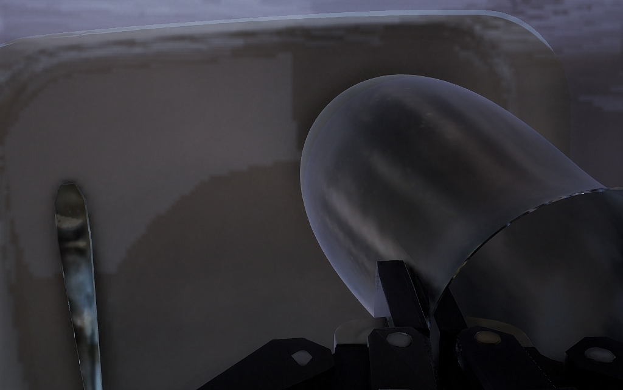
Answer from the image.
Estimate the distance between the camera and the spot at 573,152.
27 cm
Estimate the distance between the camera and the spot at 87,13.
19 cm
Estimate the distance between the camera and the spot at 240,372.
11 cm
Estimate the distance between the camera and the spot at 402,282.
15 cm
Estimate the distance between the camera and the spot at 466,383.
12 cm
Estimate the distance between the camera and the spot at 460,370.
12 cm
